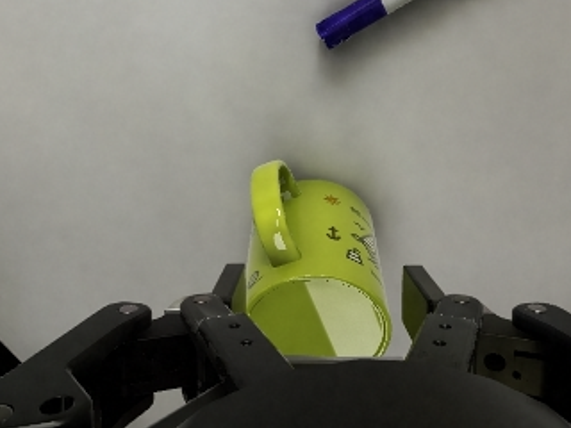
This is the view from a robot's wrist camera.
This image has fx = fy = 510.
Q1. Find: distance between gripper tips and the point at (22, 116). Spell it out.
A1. twenty-four centimetres

